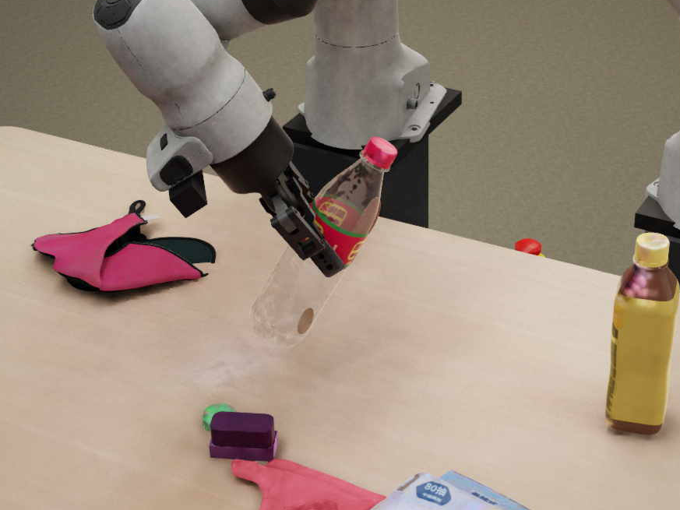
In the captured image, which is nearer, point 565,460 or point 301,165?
point 565,460

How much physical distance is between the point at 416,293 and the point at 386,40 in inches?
15.22

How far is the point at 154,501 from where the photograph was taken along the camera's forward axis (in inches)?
54.88

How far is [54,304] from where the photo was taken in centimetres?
167.7

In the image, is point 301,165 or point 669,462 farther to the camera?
point 301,165

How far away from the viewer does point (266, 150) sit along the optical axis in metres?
1.351

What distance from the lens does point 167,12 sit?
1.264 metres

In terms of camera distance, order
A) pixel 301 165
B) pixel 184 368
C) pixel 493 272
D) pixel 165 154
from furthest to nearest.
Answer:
pixel 301 165 > pixel 493 272 > pixel 184 368 > pixel 165 154

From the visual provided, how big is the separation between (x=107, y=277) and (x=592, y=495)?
61.2 cm

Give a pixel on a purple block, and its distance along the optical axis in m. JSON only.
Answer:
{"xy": [254, 441], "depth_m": 1.425}

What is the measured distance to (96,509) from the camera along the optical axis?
138.6 centimetres

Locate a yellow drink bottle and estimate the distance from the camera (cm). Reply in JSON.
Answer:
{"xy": [640, 288], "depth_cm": 136.4}

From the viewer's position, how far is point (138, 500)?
54.95 inches

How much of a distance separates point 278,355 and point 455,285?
23.5 cm

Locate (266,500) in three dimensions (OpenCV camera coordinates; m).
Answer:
(-0.069, 0.230, 1.377)

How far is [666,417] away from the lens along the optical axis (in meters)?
1.475

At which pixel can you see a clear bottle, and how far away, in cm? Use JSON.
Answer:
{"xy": [342, 205], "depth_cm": 140.4}

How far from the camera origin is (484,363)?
156.0 cm

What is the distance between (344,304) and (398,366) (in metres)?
0.130

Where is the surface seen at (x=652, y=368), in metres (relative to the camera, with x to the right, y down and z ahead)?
(0.297, 0.108, 1.399)
